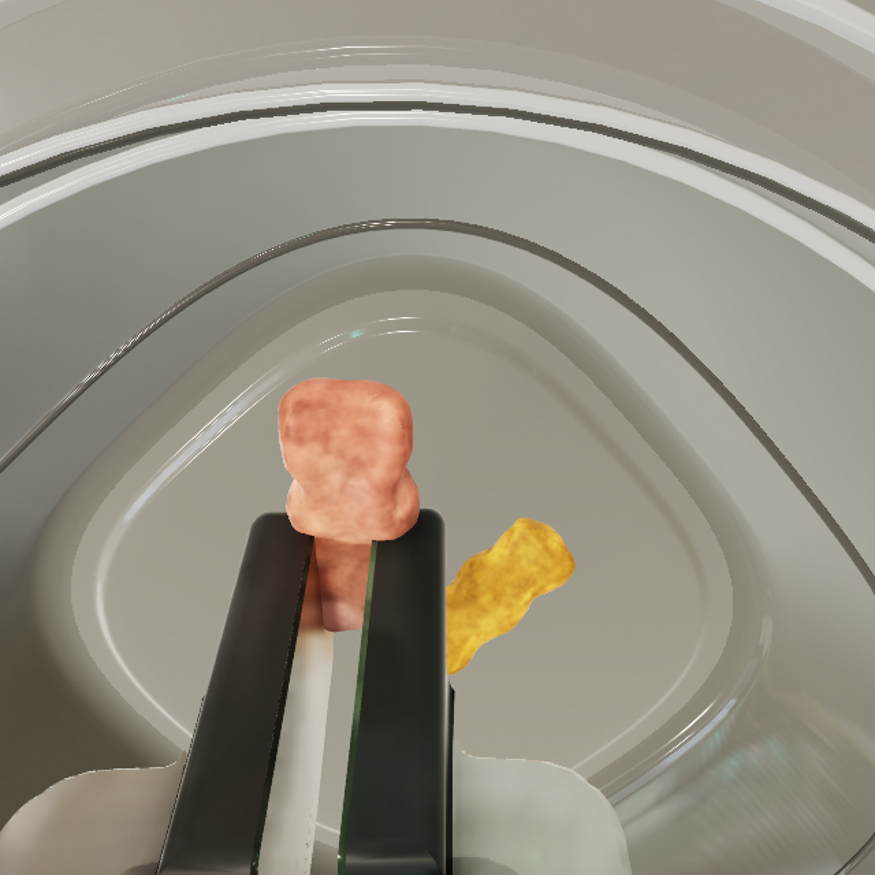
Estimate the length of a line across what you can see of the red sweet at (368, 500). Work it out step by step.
Actual span: about 1.2 cm
Edge pixels: (285, 508), (419, 496)
Span in pixels = sqrt((419 - 285)^2 + (508 - 496)^2) = 135 px
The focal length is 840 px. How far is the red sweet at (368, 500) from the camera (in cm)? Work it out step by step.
Distance from the camera = focal length * actual span / span in pixels = 840 * 1.2 / 135 = 7.5 cm
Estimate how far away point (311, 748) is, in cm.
7.6
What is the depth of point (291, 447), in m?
0.072
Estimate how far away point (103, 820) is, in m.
0.059
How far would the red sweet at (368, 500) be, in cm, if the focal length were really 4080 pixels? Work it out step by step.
Distance from the camera = focal length * actual span / span in pixels = 4080 * 1.2 / 135 = 36.3 cm
